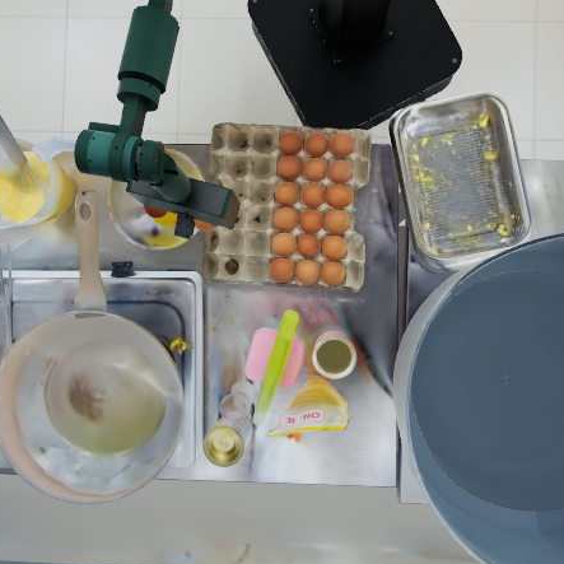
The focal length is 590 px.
Query: Compared to 300 mm, is the rectangular container at (461, 152) wider? (yes/no)
Result: No.
Query: What's the camera depth reading for the egg tray at (255, 149)?
Result: 1111 mm.
Query: Measure the straight-line distance from the large grey metal pot at (536, 413) to the yellow oil pouch at (327, 404).
Result: 428 mm.
Query: I'd like the distance from the camera to the rectangular container at (461, 152).
Result: 1129 mm.
Query: How far does the camera sit from the yellow oil pouch at (327, 404)?
Result: 979 mm.
